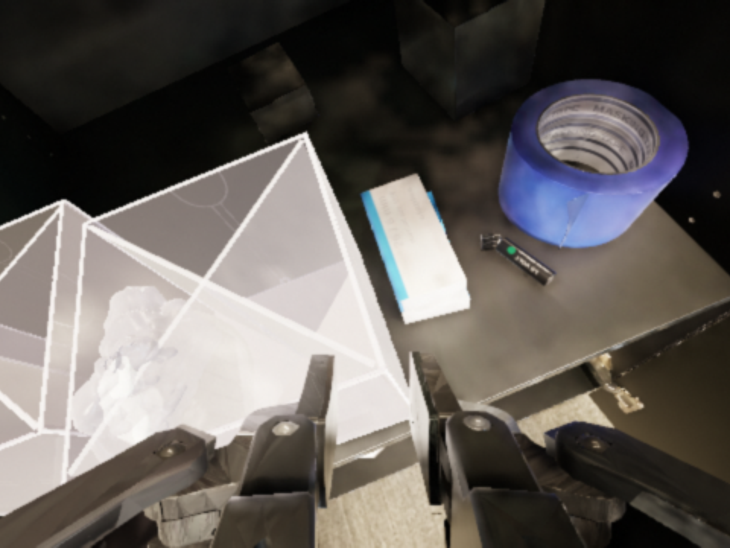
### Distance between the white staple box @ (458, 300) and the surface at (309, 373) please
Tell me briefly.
Just about 8.6 in.

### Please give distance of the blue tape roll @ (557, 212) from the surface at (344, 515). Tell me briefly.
Roughly 25.8 in in a straight line.

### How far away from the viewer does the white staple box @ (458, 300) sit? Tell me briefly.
Somewhere near 11.9 in.

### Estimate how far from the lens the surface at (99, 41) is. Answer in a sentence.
It's roughly 19.3 in from the lens.

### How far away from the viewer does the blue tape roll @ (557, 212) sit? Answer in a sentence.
The depth is 11.4 in.

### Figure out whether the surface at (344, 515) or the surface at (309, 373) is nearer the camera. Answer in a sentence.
Pretty sure it's the surface at (309, 373).

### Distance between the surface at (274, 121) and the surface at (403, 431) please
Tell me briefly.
Somewhere around 14.0 in.

